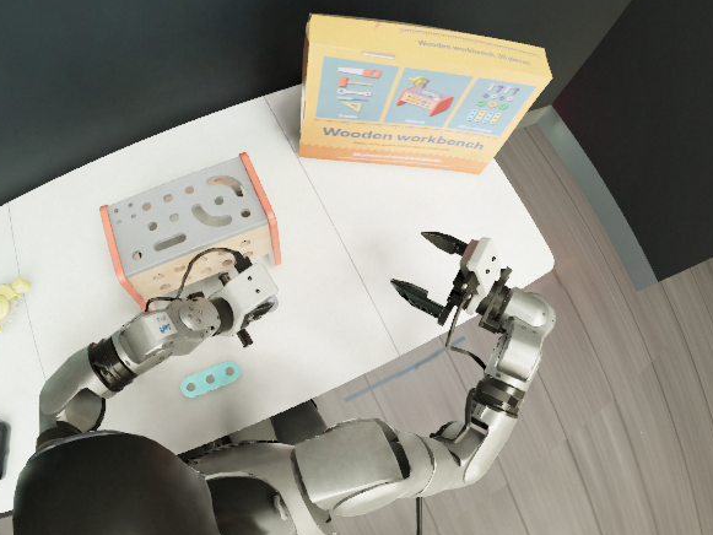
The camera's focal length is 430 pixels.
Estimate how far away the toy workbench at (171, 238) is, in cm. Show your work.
Actual size ≈ 24.4 cm
Edge pixels: (111, 259), (271, 205)
Size in the image = sqrt((271 - 111)^2 + (259 - 205)^2) = 169 px
Depth = focal length * actual size / size in the image = 430 * 24.4 / 169 = 62.1 cm
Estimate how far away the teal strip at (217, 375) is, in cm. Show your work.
Actual size ≈ 10.4 cm
Edge pixels: (181, 390), (239, 367)
Size in the image = sqrt((239 - 181)^2 + (390 - 367)^2) = 62 px
Depth = focal length * actual size / size in the image = 430 * 10.4 / 62 = 72.1 cm
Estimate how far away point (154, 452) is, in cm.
19.1
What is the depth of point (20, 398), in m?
0.660
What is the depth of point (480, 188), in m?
0.840
